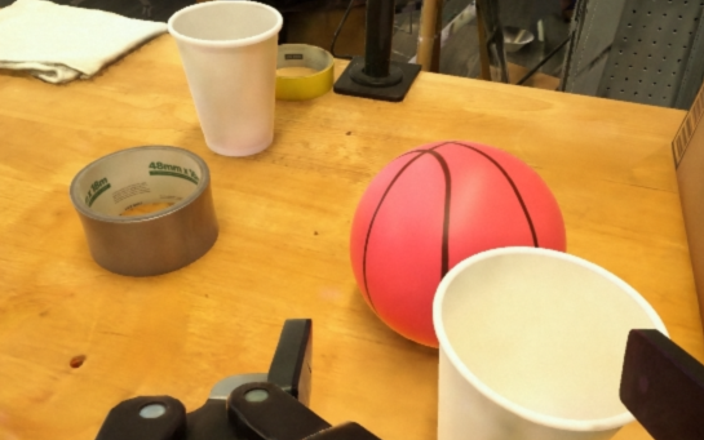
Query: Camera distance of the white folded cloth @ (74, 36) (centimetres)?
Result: 64.7 cm
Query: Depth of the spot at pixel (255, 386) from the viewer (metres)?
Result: 0.112 m
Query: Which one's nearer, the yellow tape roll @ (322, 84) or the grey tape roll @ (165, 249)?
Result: the grey tape roll
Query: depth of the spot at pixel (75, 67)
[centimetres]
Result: 59.7 cm
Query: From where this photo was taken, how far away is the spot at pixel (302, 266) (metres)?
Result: 0.398 m
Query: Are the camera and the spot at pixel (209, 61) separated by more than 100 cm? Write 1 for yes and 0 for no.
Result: 0
